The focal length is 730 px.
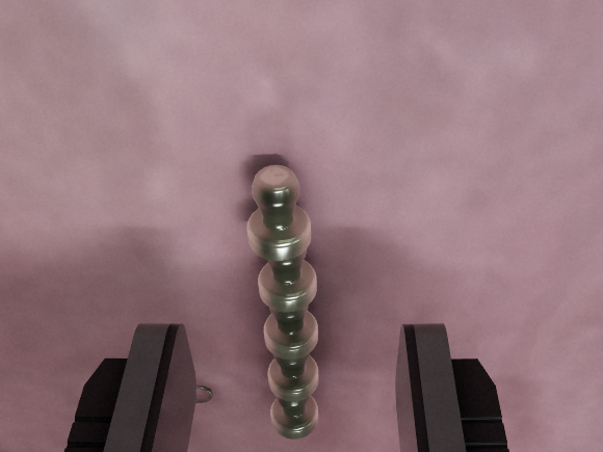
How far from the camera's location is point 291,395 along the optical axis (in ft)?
0.539

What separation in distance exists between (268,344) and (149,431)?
0.053m

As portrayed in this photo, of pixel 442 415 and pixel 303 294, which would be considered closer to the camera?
pixel 442 415

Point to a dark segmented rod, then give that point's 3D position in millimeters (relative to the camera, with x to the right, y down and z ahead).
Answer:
[288,244], at (-2, 3, 129)

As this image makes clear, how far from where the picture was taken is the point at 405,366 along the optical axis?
0.371ft

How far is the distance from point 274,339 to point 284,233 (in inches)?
1.30

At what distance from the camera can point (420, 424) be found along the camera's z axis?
10.3cm

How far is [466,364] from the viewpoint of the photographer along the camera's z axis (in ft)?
0.376

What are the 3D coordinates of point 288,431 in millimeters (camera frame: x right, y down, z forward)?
(-3, 49, 175)

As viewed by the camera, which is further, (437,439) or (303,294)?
(303,294)

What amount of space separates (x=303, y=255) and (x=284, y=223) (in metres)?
0.010

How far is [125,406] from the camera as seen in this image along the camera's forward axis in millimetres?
107

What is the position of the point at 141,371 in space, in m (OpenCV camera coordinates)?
(-0.024, 0.022, 0.111)

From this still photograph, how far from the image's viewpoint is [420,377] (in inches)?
4.27

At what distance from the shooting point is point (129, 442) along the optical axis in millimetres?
103

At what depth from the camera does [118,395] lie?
113 millimetres
